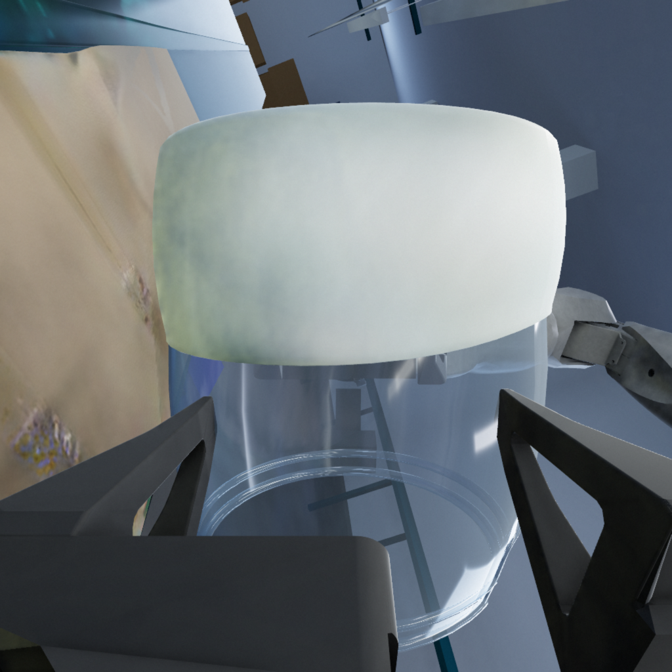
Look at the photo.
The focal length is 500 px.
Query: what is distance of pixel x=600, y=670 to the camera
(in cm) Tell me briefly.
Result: Depth: 10.4 centimetres.
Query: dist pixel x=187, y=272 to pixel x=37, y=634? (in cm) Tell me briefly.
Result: About 10.4 centimetres.
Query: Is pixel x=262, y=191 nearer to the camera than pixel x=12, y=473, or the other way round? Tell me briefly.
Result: Should be pixel x=262, y=191.
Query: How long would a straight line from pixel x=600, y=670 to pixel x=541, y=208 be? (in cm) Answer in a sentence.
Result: They're about 12.0 centimetres apart.
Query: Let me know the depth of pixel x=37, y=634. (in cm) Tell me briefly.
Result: Somewhere near 7.2 centimetres.
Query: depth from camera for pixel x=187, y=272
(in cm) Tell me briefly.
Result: Looks like 15.5 centimetres.
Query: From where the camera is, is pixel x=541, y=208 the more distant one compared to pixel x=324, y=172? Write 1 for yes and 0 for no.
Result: 1
